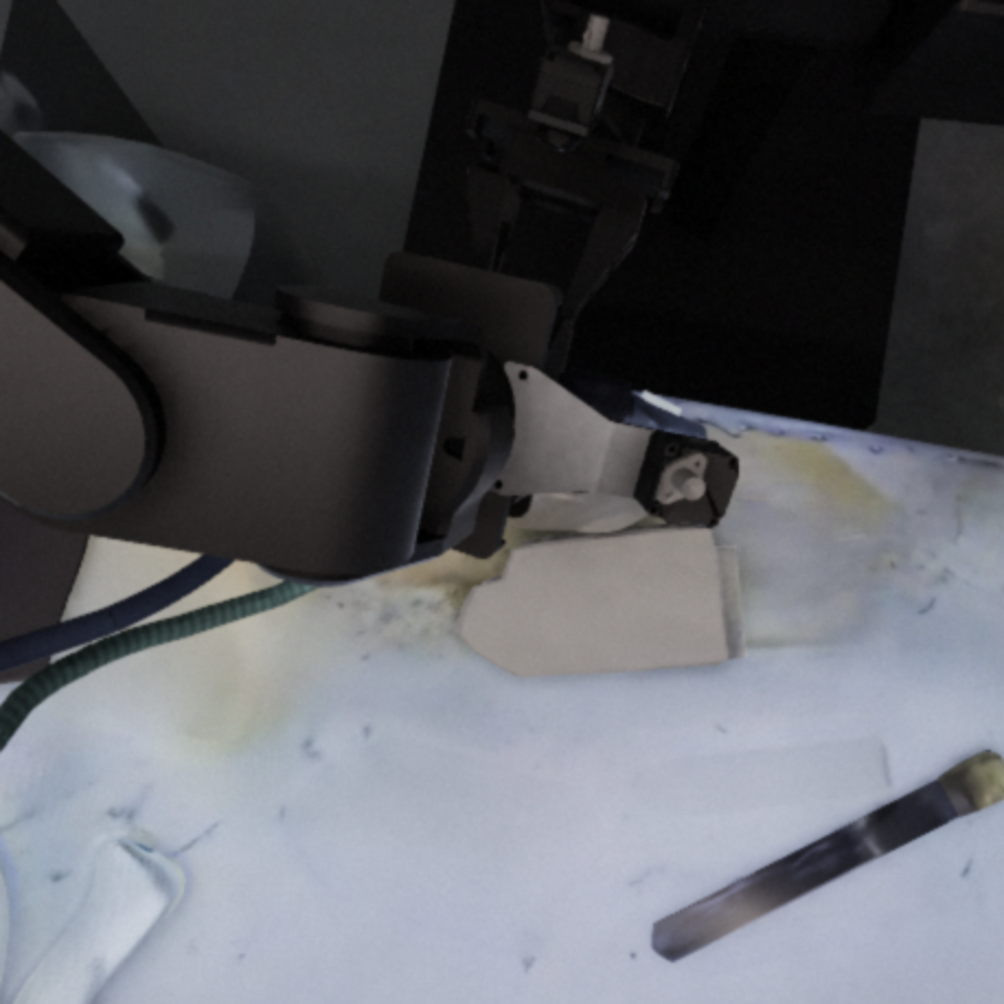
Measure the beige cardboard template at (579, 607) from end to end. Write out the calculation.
Physical size ≈ 14.8 cm
Opposite edges: (465, 619), (718, 593)
Size in pixels = √((718 − 465)² + (619 − 593)²) = 254 px
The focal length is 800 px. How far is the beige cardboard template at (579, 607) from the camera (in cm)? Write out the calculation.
Depth = focal length × physical size / size in pixels = 800 × 14.8 / 254 = 46.6 cm
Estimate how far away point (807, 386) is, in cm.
97.4
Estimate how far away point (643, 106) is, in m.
0.374
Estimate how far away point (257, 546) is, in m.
0.202
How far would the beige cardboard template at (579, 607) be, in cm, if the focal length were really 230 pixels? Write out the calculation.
Depth = focal length × physical size / size in pixels = 230 × 14.8 / 254 = 13.4 cm
